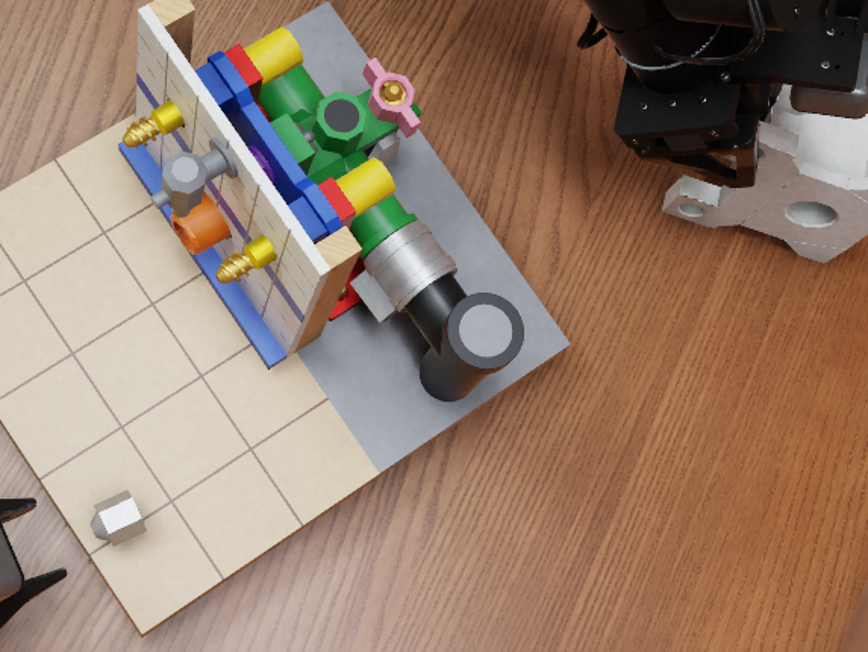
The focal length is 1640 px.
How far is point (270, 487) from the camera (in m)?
0.92
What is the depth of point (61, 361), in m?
0.92
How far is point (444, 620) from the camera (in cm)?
95.3
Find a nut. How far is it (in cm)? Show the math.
Location: (121, 513)
Edge pixels: (93, 530), (139, 509)
Size in pixels = sqrt((139 - 93)^2 + (530 - 509)^2) = 51 px
Actual size ≈ 2.7 cm
Depth = focal length * actual size / size in pixels = 1640 * 2.7 / 51 = 86.8 cm
